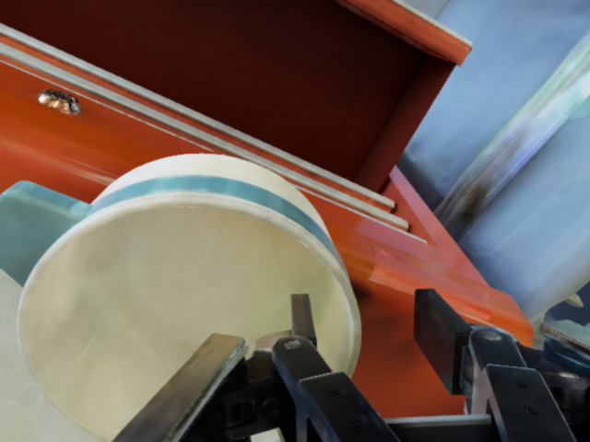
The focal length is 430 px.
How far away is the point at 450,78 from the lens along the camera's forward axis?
2.705 feet

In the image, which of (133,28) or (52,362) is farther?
(133,28)

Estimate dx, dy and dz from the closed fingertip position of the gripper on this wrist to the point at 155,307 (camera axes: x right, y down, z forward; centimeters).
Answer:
(-9.6, 0.7, 4.7)

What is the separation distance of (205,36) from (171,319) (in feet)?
1.100

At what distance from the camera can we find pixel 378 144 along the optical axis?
0.505 metres

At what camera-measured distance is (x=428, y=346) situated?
0.153 metres

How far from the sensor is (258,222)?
0.655 feet

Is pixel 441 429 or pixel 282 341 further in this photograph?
pixel 282 341

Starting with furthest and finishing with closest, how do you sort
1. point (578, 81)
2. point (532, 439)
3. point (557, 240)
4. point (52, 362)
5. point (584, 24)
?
point (584, 24)
point (578, 81)
point (557, 240)
point (52, 362)
point (532, 439)

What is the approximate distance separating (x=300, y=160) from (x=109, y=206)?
0.885ft

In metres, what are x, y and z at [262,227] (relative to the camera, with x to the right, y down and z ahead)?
(-0.015, 0.003, 0.201)

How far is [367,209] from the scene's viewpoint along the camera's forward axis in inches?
14.43

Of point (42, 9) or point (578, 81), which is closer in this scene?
point (42, 9)

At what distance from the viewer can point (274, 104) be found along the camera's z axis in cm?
48.6

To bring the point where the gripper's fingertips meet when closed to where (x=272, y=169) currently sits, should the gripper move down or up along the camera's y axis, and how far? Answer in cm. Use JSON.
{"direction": "up", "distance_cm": 7.7}

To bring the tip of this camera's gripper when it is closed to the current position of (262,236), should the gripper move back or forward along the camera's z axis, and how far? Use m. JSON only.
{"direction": "forward", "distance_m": 0.034}

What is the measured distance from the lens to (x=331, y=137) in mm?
508

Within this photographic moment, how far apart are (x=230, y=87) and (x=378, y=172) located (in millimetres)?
188

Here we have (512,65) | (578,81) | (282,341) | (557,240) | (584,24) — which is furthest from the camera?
(512,65)

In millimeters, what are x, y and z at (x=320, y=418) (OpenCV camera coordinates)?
(5, 39, 85)

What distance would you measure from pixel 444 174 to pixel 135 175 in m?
0.581

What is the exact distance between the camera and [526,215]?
0.464 m

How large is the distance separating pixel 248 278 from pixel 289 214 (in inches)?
2.99

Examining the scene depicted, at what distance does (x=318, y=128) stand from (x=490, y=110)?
1.006 feet

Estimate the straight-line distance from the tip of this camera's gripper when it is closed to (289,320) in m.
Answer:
0.063

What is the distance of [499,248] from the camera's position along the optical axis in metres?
0.476

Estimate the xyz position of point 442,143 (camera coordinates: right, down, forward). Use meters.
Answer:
(0.247, -0.130, 0.719)
